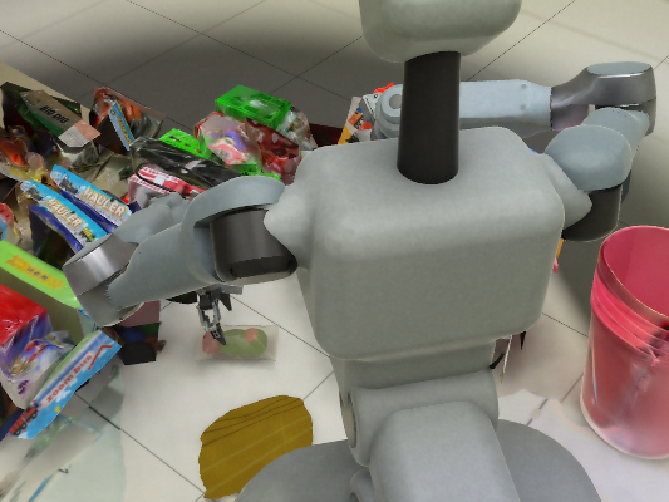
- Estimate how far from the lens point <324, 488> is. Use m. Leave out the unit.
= 1.4
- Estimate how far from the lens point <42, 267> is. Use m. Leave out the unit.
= 1.8
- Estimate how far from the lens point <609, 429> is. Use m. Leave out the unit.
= 1.7
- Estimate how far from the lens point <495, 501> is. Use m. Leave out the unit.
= 1.1
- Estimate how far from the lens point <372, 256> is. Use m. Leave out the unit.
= 1.0
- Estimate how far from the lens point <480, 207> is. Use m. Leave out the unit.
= 1.0
